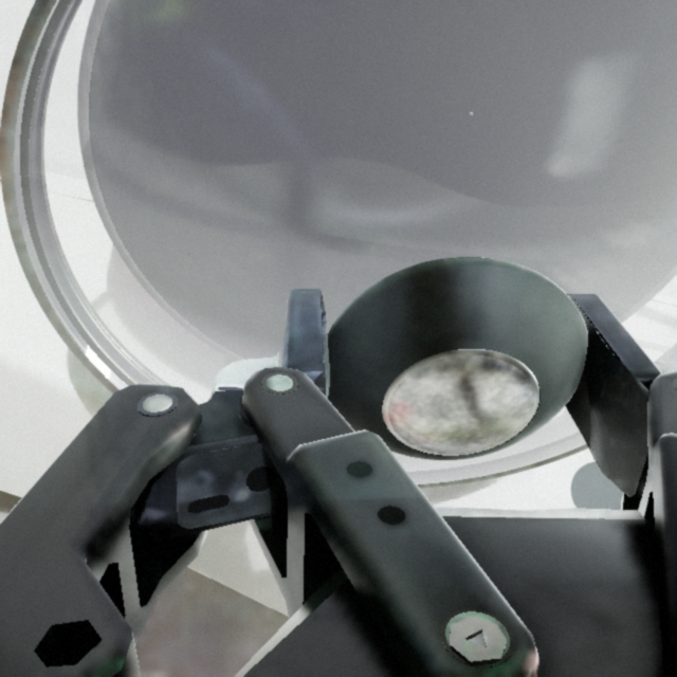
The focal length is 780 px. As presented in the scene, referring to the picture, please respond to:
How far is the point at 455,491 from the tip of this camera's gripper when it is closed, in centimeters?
18.1

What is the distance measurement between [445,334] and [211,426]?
0.045 meters

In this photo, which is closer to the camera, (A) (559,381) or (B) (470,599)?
(B) (470,599)

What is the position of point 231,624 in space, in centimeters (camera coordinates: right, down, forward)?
(-8.1, 21.7, 59.0)

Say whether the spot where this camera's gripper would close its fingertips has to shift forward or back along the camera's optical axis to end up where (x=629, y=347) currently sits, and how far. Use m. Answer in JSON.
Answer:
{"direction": "back", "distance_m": 0.029}

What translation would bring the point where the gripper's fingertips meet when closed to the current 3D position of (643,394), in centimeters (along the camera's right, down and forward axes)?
(2.8, 1.1, -4.2)

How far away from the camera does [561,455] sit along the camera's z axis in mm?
239

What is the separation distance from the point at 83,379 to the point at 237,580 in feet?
0.391

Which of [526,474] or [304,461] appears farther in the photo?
[526,474]

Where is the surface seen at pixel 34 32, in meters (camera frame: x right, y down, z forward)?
(-0.058, -0.058, 0.148)

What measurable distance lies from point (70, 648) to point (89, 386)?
0.240m

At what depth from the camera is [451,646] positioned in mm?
72

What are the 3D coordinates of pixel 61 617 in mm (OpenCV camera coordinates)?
(-28, 28, 78)

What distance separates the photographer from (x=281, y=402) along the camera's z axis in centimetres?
11.7

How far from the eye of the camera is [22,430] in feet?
1.088

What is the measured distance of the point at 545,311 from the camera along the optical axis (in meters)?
0.142

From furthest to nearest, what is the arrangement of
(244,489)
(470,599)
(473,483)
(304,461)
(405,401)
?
(473,483) → (405,401) → (244,489) → (304,461) → (470,599)

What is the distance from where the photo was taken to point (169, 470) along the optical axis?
0.114 metres

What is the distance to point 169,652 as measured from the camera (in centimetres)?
56.4

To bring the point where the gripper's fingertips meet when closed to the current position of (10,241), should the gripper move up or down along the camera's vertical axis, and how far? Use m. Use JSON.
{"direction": "up", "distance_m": 0.038}

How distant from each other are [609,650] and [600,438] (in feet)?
0.228

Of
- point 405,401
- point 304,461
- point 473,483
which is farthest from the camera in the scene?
point 473,483

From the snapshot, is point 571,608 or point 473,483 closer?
point 571,608

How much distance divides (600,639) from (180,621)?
55.2 centimetres

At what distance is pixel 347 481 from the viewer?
93 mm

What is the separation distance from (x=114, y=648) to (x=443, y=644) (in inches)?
1.24

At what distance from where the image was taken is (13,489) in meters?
0.361
